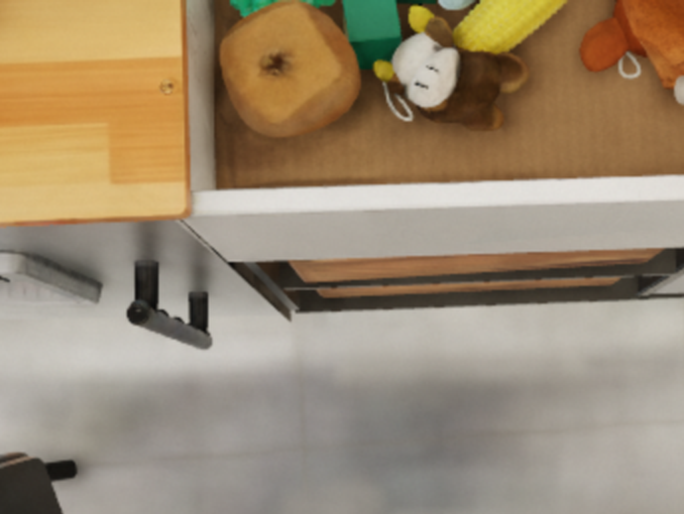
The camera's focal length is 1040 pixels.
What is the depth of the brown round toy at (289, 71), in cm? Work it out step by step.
Actual size: about 6.8 cm
Edges: (259, 10), (318, 128)
Size in the image = sqrt((318 - 259)^2 + (128 - 10)^2) = 132 px
Distance from the camera = focal length * actual size / size in the image = 1040 * 6.8 / 132 = 53.6 cm
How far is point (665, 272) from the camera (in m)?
0.860
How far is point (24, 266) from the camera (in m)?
0.611
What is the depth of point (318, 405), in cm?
106.6
